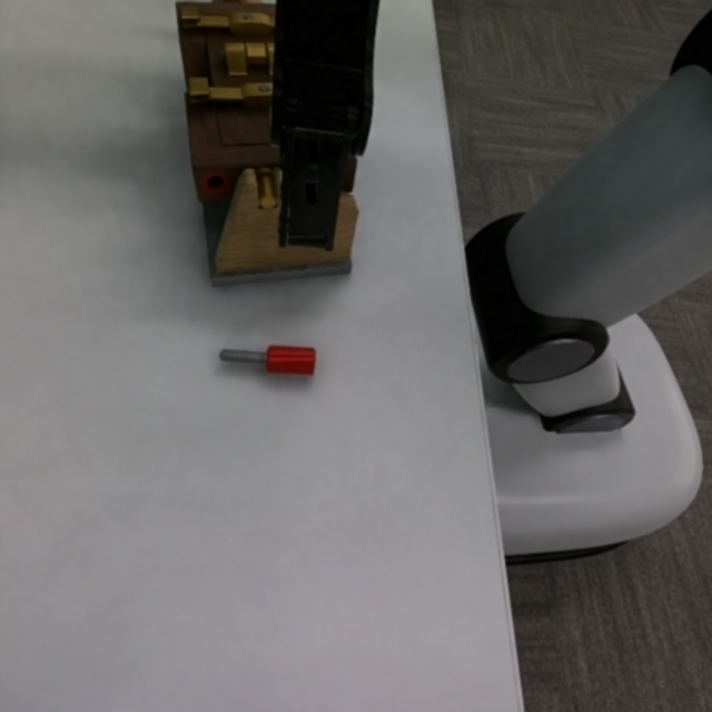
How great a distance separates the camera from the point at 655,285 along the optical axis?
482mm

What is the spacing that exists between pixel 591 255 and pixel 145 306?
40.1 cm

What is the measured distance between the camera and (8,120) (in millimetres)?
363

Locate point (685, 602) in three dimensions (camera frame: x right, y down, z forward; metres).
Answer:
(0.666, 0.498, 0.993)

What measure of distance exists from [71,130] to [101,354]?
0.197 m

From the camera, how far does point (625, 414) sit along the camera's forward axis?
2.540 feet

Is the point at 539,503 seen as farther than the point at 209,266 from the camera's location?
Yes

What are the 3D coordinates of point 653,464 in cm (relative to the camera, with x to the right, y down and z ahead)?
(49.5, 18.0, 81.8)

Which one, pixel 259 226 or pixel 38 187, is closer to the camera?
pixel 259 226

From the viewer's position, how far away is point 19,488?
244 mm

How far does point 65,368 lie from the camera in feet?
0.907

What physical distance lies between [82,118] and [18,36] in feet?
0.393

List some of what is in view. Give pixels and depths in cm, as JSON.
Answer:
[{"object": "lock pin", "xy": [280, 364], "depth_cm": 28.0}]

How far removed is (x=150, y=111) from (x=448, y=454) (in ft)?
1.132

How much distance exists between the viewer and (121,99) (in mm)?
389

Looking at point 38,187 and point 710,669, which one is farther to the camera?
point 710,669

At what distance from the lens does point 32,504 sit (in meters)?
0.241

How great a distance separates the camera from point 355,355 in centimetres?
30.5
